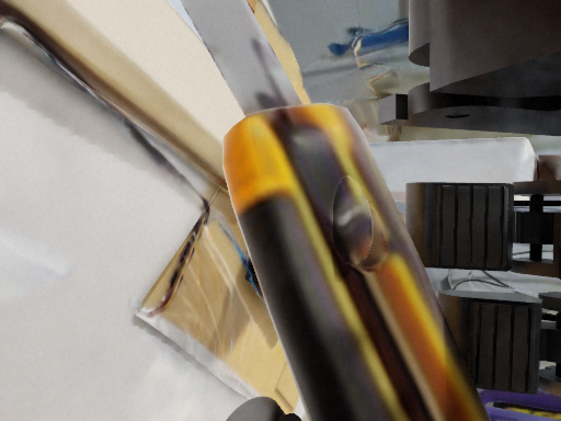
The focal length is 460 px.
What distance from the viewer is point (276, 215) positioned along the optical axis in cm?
9.8

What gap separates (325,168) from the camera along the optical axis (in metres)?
0.109

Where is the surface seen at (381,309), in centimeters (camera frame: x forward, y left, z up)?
(10.1, -2.2, -2.1)

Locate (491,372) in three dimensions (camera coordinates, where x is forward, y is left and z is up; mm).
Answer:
(114, -52, -40)

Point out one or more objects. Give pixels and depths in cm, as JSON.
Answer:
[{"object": "yellow black utility knife", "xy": [316, 245], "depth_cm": 9.8}]

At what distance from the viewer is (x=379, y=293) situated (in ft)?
0.336

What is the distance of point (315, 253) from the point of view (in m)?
0.097

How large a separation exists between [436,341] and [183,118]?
0.211 metres

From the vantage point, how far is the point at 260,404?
91 mm

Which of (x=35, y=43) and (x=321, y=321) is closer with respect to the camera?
(x=321, y=321)

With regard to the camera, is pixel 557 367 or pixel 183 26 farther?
pixel 183 26

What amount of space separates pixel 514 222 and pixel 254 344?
0.977 ft

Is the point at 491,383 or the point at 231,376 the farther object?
the point at 231,376

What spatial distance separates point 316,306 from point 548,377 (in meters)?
0.073

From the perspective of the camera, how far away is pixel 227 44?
11.5cm

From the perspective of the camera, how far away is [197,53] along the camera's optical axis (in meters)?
0.282

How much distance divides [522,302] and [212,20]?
10.5 cm

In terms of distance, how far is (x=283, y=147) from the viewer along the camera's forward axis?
105mm
